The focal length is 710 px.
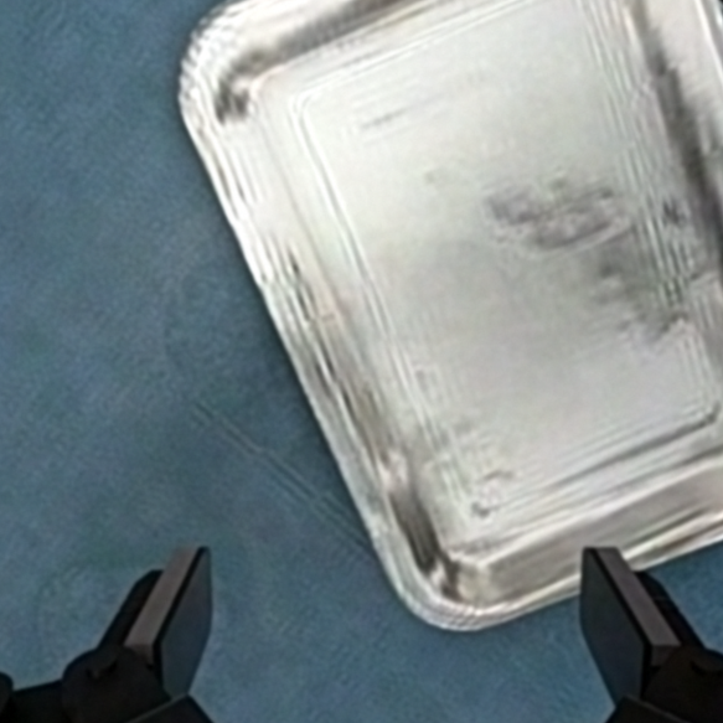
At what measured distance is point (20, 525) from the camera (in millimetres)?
311

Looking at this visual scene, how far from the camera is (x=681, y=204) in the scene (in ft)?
0.89

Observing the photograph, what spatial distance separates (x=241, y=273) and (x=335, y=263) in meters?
0.04

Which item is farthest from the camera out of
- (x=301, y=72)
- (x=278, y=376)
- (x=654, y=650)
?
(x=278, y=376)

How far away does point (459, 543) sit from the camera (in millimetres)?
310

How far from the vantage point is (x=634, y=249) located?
0.28 meters

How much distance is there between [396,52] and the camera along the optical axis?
0.26 metres

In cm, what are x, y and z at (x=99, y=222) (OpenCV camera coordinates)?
(-10.3, -5.6, 27.8)

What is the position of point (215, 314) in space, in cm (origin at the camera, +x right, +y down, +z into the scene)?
(-5.9, -2.0, 28.7)

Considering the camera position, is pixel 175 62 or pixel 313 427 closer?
pixel 175 62

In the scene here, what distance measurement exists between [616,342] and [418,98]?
0.413 feet

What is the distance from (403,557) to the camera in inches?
11.49

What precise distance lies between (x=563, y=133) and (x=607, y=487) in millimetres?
148

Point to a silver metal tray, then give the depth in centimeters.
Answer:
(465, 199), 27.2 centimeters

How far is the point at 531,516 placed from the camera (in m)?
0.31

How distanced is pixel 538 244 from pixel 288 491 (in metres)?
0.15

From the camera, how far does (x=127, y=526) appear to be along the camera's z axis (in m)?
0.31
